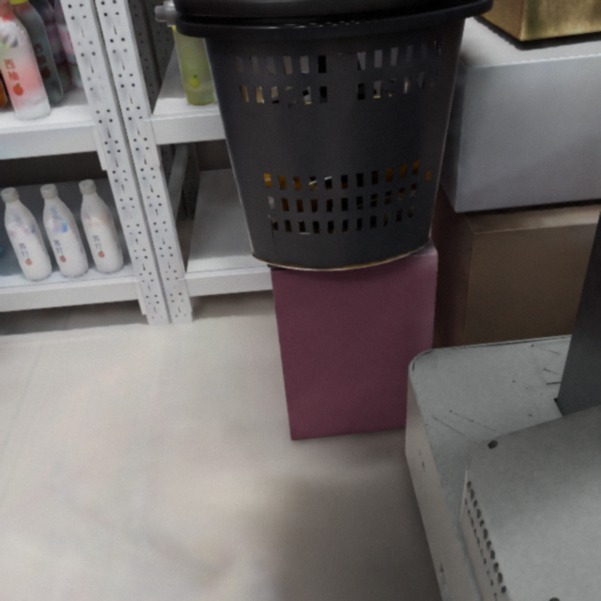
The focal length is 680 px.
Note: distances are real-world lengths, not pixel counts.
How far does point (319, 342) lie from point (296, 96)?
43.5 cm

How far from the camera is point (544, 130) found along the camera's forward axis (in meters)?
0.957

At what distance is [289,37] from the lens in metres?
0.707

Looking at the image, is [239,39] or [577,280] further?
[577,280]

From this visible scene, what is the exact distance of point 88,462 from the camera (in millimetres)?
1229

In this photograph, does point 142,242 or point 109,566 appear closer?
point 109,566

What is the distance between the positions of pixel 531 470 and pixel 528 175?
0.482 meters

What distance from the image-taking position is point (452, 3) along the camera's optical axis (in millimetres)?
730

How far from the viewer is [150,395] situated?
1.353 m

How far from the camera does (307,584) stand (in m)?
1.014

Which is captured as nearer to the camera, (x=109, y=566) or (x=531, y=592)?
(x=531, y=592)

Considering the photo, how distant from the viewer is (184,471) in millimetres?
1197

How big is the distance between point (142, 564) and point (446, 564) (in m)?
0.480

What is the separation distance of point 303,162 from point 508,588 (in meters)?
0.519

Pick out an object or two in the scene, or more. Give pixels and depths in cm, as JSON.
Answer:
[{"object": "dark grey plastic basket", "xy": [321, 133], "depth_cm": 80.8}, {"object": "white drink bottle", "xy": [72, 265], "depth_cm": 144.9}]

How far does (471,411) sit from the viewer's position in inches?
37.01

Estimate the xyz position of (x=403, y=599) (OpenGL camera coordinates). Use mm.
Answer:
(149, -434, -985)

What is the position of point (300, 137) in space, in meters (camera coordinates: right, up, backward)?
(0.001, 0.195, -0.814)
